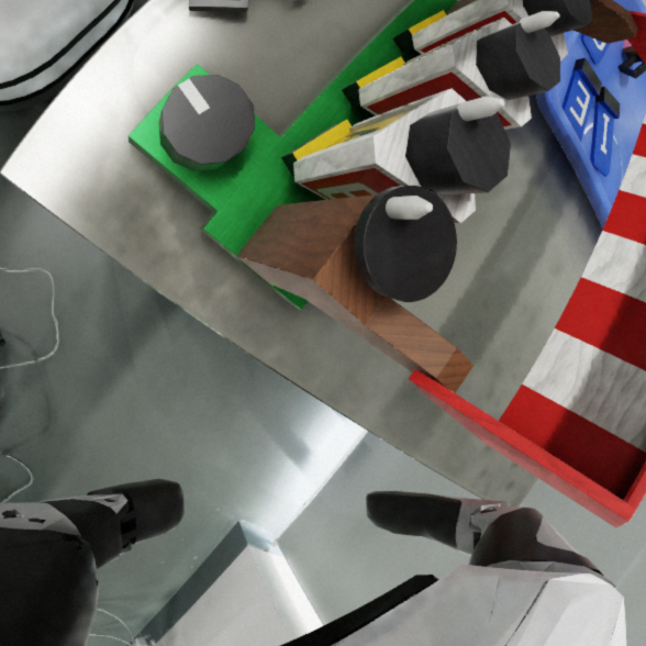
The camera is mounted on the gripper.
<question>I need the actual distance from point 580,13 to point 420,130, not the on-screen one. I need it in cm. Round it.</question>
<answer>11 centimeters</answer>
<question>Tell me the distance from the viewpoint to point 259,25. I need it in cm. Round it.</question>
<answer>21 centimeters</answer>
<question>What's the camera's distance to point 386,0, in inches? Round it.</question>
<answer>9 inches</answer>
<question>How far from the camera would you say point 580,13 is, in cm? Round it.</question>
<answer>14 centimeters</answer>
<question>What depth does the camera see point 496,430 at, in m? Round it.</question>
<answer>0.12 meters</answer>
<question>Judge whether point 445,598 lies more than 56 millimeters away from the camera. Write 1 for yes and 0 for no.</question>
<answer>0</answer>
